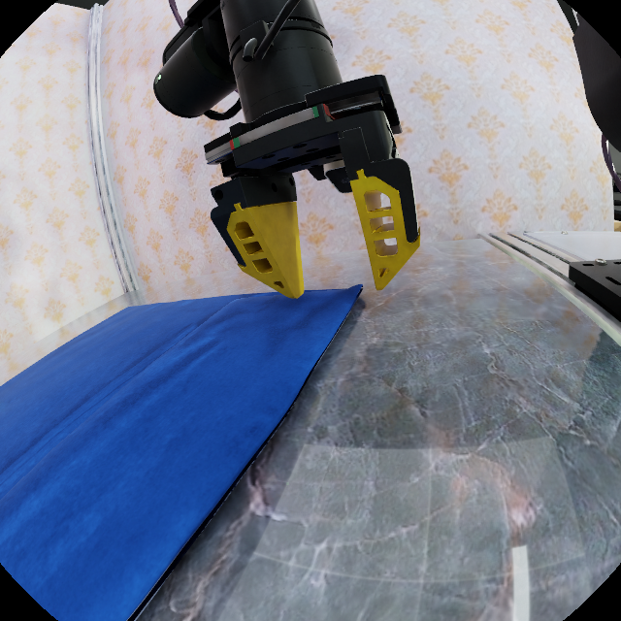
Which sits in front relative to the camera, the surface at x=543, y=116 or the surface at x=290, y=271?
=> surface at x=290, y=271
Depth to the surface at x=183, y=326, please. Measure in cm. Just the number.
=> 19.3
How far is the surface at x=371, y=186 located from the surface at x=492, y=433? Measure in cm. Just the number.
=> 9.9
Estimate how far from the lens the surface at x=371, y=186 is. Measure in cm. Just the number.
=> 10.3
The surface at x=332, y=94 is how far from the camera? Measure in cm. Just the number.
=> 8.6
